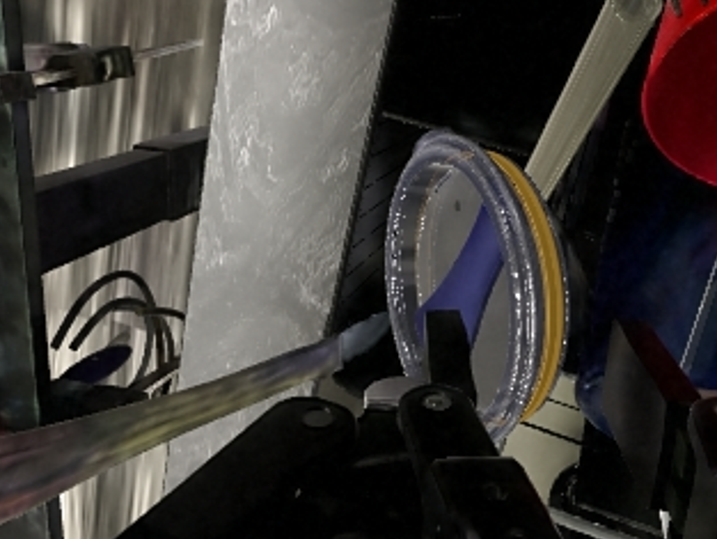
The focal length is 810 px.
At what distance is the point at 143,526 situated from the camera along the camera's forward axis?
9.7cm

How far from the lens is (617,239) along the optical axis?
9.41 inches

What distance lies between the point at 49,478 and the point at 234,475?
120 mm

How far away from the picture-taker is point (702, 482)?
0.375ft

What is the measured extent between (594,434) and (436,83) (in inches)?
5.65

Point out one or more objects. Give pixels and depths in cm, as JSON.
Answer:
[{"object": "drinking straw", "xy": [610, 47], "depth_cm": 15.5}]

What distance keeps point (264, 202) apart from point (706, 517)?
350 mm

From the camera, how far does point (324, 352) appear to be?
0.261 m

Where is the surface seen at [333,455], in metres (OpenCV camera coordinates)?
(-0.004, 0.027, 0.116)

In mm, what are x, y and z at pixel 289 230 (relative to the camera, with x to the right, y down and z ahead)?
(-37, -21, 438)

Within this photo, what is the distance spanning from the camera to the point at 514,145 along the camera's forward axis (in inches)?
8.97

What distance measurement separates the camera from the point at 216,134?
434 millimetres

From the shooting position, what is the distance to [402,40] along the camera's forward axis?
0.775ft

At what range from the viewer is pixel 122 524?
1.767 m
